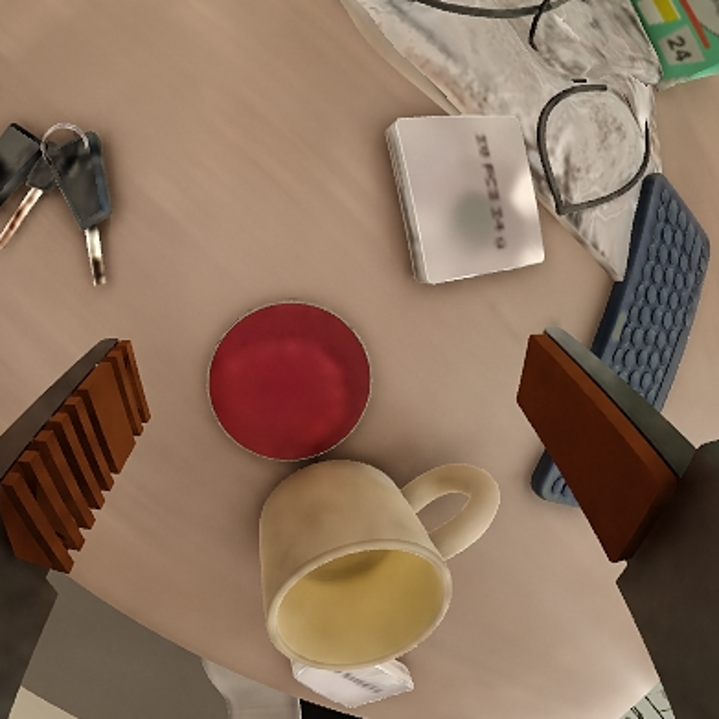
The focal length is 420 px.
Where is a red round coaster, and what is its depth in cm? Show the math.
Location: (274, 350)
Opposite edges: (207, 381), (371, 381)
Size in pixels = 371 - 207 = 164 px
Physical size: about 9.0 cm
Depth = focal length * physical size / size in pixels = 420 * 9.0 / 164 = 23.0 cm
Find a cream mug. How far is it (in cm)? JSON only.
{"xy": [330, 607], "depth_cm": 22.5}
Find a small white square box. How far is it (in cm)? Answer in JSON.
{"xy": [445, 168], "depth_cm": 20.5}
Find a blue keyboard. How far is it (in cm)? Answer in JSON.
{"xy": [646, 295], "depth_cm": 25.1}
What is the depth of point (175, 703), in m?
1.177
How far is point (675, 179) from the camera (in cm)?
25.6
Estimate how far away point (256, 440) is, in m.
0.231
